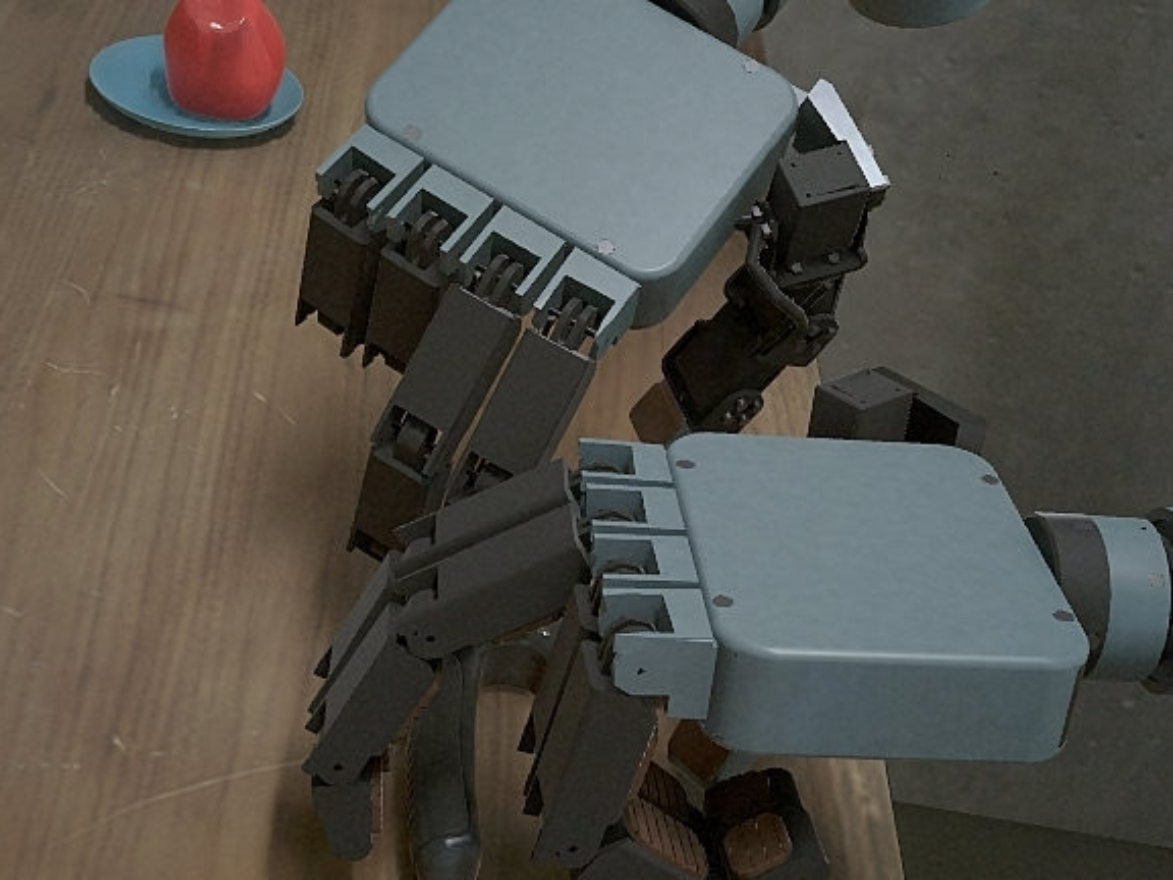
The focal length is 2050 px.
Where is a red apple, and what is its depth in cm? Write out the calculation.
Location: (225, 64)
Edge pixels: (165, 60), (284, 60)
Apparent size = 284 − 165 = 119 px
True size ≈ 5.4 cm
Depth = focal length × true size ÷ apparent size = 2050 × 5.4 ÷ 119 = 93.0 cm
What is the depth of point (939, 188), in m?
1.618
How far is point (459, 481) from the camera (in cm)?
58.4
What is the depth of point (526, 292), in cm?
57.2
